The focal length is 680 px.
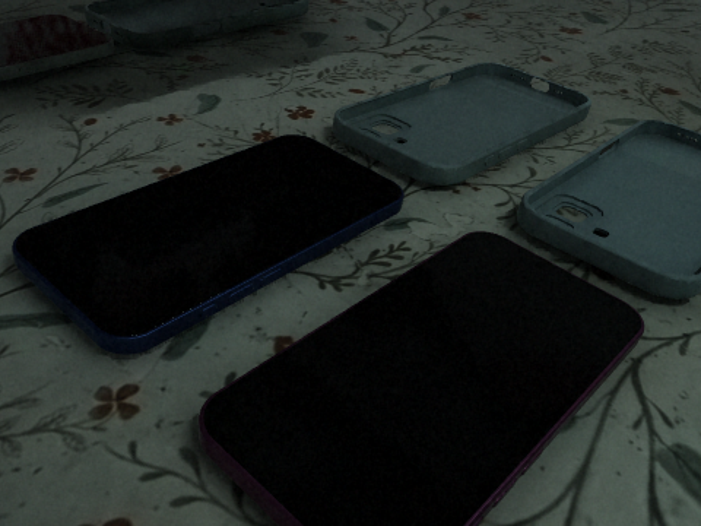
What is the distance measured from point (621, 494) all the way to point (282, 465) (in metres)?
0.092

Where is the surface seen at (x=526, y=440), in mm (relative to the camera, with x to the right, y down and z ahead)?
(47, 48, 186)

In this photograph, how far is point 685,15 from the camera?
60.2 centimetres

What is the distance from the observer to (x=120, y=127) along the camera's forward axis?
0.325 m

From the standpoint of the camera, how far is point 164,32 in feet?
1.352

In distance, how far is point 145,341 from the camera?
20.1 centimetres

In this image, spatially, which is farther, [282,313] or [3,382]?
[282,313]

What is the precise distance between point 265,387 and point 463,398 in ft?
0.186

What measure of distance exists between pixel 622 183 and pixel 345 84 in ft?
0.540

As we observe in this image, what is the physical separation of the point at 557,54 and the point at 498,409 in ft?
1.177

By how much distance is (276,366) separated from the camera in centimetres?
19.4

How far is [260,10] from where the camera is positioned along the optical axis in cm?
46.0

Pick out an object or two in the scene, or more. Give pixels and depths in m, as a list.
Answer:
- black phone [348, 425]: 0.181 m

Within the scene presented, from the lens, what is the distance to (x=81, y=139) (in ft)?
1.022

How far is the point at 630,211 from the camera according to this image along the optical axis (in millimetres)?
305

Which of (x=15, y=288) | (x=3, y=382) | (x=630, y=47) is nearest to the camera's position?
(x=3, y=382)

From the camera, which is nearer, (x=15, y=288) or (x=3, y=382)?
(x=3, y=382)

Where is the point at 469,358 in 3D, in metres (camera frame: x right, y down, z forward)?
(0.036, 0.029, 0.209)
